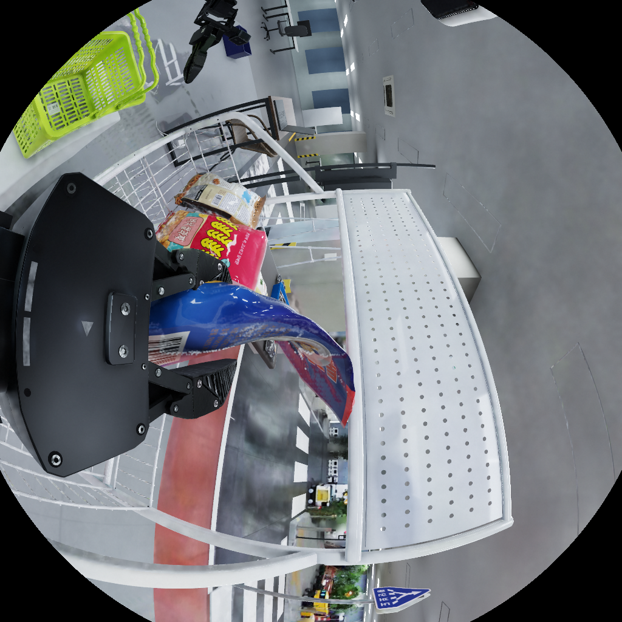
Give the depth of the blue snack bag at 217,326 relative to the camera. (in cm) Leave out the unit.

13.2

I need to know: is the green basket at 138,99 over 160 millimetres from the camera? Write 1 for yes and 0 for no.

1

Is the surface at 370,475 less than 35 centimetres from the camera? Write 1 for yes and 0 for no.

1

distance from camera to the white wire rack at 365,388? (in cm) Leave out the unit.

26.3

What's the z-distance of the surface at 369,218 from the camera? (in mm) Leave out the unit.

472

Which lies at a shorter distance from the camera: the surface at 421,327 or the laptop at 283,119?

surface at 421,327

